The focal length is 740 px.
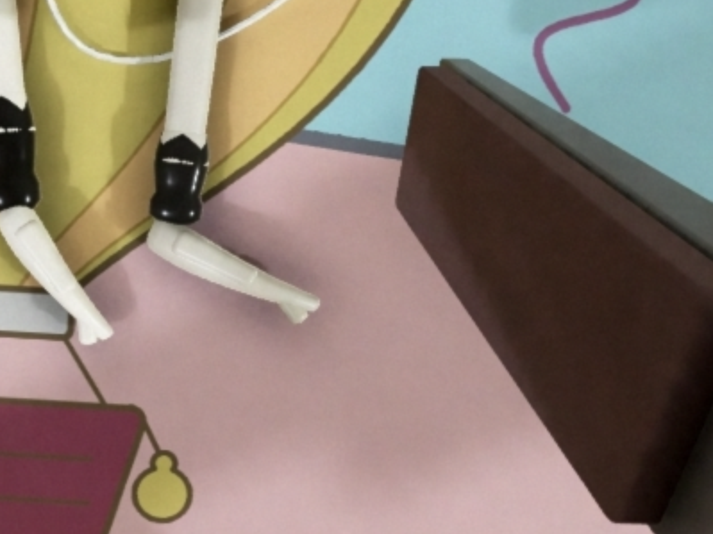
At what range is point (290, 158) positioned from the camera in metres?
0.154

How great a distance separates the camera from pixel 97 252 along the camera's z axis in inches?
5.75

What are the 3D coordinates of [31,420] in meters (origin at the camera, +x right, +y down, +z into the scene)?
(-0.069, 0.033, 0.148)

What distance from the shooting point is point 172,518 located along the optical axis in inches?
6.29

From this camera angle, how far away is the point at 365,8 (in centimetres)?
15.3

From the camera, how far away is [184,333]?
6.06 inches

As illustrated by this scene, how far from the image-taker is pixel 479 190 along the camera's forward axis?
8.0 centimetres

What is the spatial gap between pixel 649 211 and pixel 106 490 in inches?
5.14

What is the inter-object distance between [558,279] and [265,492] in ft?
0.376

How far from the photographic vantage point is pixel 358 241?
0.160 metres

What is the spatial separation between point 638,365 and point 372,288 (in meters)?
0.107

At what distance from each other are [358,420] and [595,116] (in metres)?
0.079

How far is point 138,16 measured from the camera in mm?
141

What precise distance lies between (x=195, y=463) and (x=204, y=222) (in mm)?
52

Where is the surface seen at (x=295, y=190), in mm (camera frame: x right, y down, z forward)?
(-13, -16, 155)

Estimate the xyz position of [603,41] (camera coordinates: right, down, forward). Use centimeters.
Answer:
(4.6, -4.6, 16.7)

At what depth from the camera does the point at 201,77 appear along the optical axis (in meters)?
0.137
